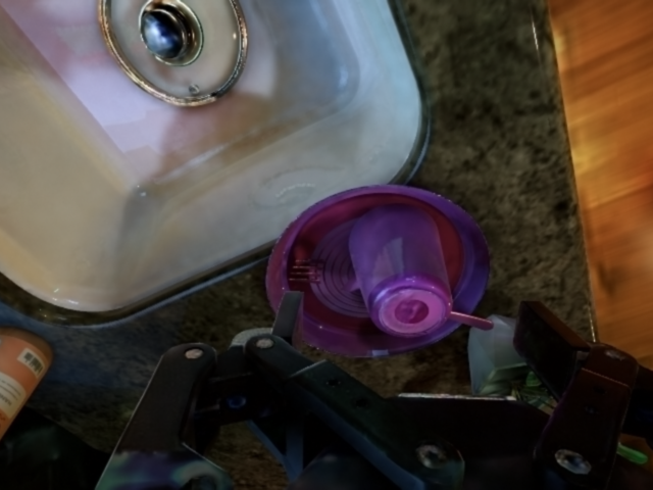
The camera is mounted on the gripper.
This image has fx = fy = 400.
Can you estimate how wide the purple container actually is?
1) 10 cm
2) 6 cm
Answer:
2
I need the length of the purple container.
1) 6 cm
2) 10 cm
Answer:
2
Looking at this photo, what's the depth of the purple container?
1) 16 cm
2) 27 cm
3) 10 cm
4) 45 cm
Answer:
2
